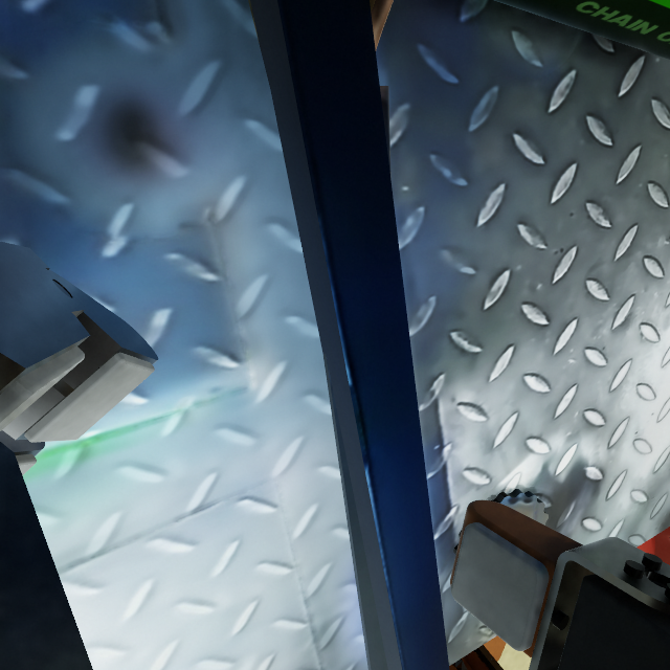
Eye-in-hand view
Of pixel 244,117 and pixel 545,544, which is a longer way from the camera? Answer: Pixel 244,117.
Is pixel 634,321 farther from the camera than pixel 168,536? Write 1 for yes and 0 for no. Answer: 1
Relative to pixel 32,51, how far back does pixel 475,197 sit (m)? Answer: 0.092 m.
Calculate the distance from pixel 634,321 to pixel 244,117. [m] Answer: 0.282 m.
